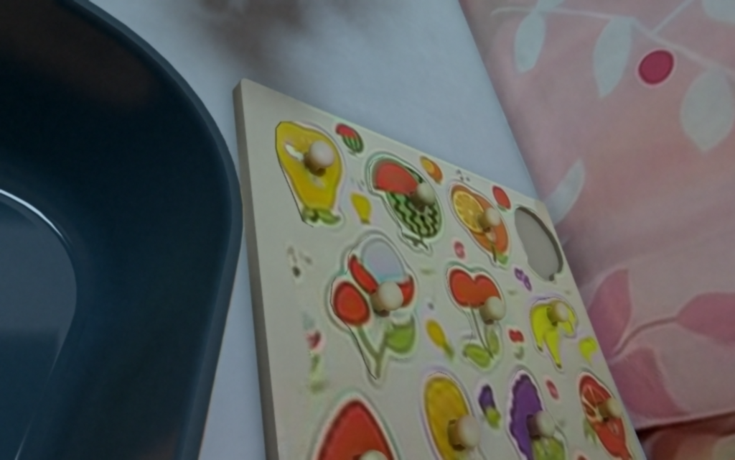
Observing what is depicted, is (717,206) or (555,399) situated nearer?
(555,399)

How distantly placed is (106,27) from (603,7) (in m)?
0.424

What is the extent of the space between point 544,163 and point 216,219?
15.69 inches

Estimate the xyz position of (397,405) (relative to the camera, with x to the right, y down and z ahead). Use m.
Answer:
(0.013, 0.075, 0.214)

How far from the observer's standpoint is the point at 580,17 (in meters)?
0.437

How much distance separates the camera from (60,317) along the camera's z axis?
0.479 ft

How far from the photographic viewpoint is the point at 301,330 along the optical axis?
197 mm

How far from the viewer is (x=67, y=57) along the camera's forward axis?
125 mm

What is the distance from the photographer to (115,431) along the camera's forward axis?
11.0 centimetres

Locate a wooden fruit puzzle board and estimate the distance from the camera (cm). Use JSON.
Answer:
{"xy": [288, 359], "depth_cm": 18.7}

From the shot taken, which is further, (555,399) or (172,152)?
(555,399)

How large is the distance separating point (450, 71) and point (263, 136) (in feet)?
0.876

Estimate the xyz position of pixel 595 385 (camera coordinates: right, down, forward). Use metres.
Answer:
(0.161, 0.110, 0.351)

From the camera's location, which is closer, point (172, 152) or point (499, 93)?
point (172, 152)

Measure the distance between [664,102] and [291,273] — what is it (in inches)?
12.95

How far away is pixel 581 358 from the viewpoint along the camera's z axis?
13.98 inches

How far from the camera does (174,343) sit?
11.0 cm

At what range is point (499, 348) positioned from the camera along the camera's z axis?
288 millimetres
